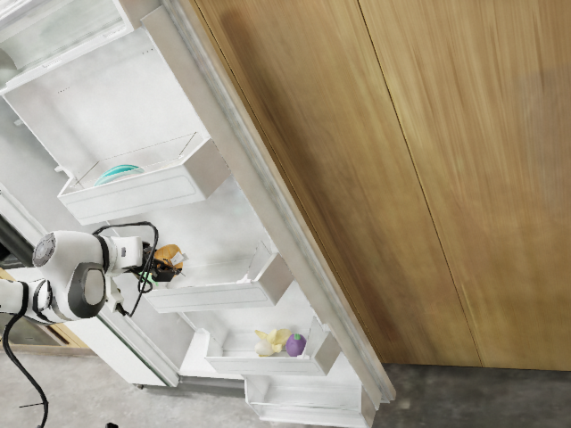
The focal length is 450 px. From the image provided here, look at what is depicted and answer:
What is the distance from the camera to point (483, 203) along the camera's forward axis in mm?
1116

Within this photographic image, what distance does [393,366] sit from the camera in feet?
5.899

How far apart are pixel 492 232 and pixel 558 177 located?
0.220m

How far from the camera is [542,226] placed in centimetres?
110.9

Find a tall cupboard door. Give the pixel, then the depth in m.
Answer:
[322,114], 1.083 m

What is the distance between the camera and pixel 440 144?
3.416 feet

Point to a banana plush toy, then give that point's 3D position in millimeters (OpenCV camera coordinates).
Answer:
(266, 346), at (-59, 406, 1366)

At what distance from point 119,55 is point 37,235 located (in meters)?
0.927

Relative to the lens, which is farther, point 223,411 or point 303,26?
point 223,411

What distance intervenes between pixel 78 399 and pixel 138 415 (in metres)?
0.501

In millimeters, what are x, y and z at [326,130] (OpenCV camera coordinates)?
(101, -208, 1111)

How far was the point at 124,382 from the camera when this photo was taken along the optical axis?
2.409 metres

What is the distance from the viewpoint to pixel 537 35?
0.827 metres

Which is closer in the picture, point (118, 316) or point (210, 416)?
point (118, 316)

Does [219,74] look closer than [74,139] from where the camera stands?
Yes

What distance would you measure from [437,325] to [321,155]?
0.751m

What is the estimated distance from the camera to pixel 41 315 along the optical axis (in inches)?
34.84

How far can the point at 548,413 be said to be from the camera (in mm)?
1437

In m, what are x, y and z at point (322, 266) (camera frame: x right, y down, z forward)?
(0.099, 0.140, 1.193)
